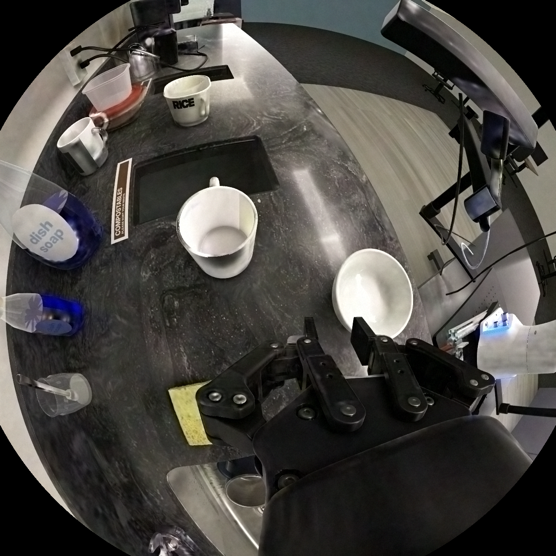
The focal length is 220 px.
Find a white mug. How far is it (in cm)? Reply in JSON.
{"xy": [220, 223], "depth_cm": 27.6}
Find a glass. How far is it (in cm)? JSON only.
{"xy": [77, 387], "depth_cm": 17.5}
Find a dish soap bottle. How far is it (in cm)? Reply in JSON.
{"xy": [63, 236], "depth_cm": 17.7}
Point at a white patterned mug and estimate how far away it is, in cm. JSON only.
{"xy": [181, 99], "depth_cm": 26.6}
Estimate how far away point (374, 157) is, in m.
1.500
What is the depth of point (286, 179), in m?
0.330
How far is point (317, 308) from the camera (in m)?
0.282
